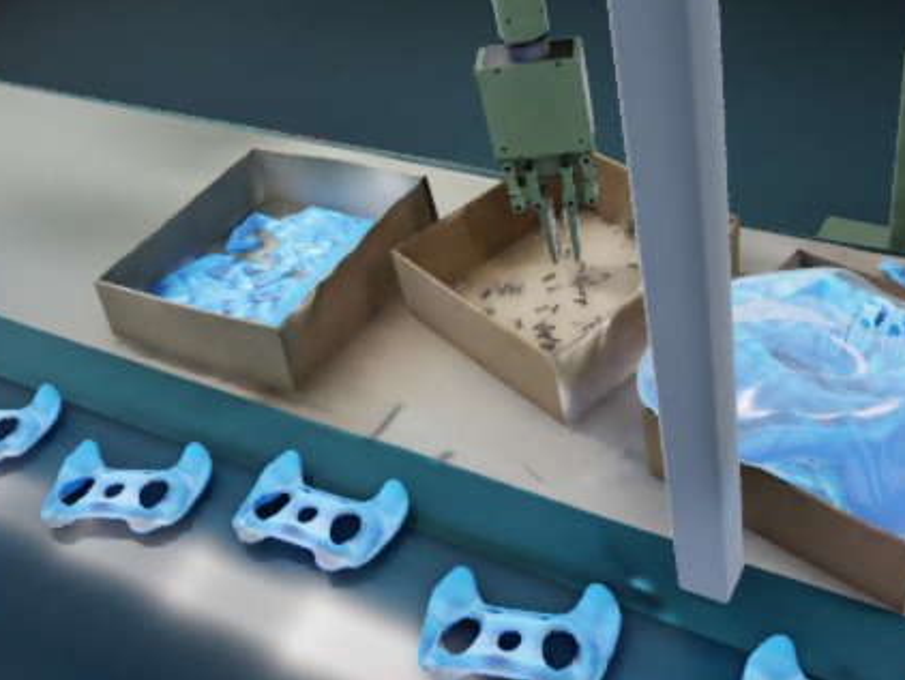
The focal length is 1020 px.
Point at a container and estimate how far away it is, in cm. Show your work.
Location: (301, 294)
Opposite edges: (174, 354), (393, 169)
Apparent size = √((393 - 174)² + (354 - 169)²) = 287 px
Real size ≈ 29.7 cm
Depth = focal length · real size / apparent size = 1020 · 29.7 / 287 = 105.6 cm
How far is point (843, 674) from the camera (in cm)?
71.0
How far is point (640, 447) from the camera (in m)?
0.882
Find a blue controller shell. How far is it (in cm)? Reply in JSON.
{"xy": [84, 468], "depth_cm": 94.4}
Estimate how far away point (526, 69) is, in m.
0.879
